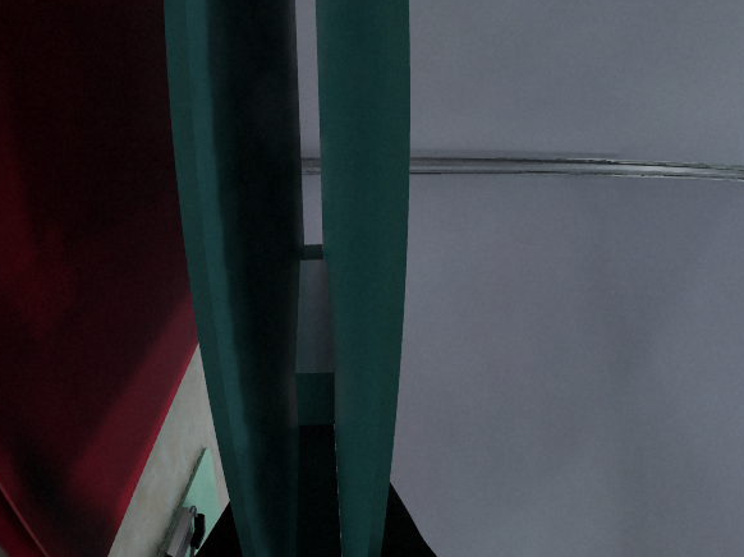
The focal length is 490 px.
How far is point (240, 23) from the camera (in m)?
0.057
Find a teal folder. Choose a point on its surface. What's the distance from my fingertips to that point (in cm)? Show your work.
Where the fingertips would meet: at (312, 486), depth ~ 9.1 cm
Teal folder: at (302, 377), depth ~ 16.6 cm
Forward = object depth - fingertip depth = 16.6 - 9.1 = 7.5 cm
Right of the fingertips ~ -0.3 cm
Down from the fingertips ~ 0.0 cm
Total distance = sqrt(forward**2 + right**2 + down**2) = sqrt(7.5**2 + (-0.3)**2 + 0.0**2) = 7.5 cm
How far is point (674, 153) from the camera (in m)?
0.684
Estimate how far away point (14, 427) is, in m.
0.089
